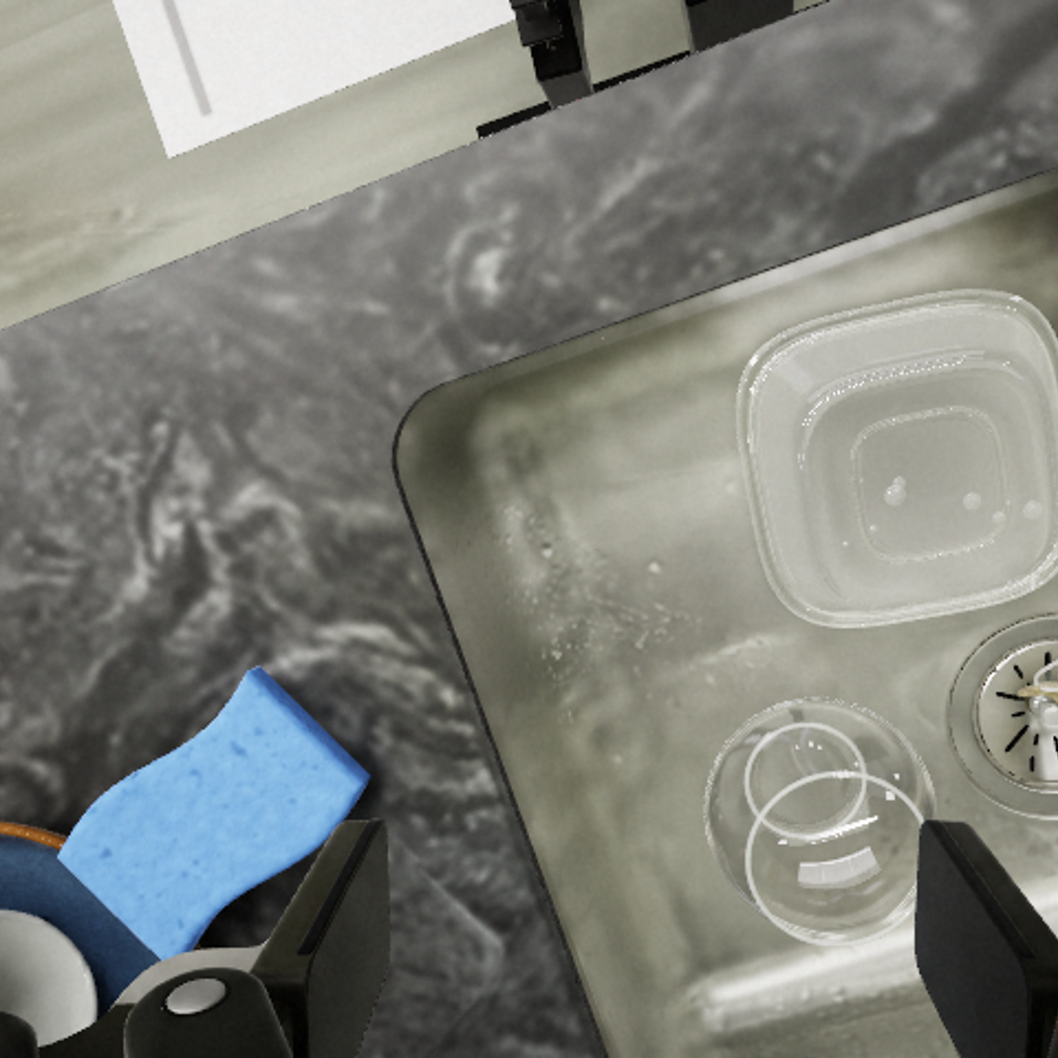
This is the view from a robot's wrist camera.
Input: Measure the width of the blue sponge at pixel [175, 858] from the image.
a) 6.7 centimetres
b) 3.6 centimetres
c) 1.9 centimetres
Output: a)
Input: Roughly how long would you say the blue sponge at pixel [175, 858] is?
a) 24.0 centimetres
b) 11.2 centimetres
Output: b)
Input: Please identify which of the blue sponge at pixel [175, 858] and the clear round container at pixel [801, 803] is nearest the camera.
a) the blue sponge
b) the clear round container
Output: a)
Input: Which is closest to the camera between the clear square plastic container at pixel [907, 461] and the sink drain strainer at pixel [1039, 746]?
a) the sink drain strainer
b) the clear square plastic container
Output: b)
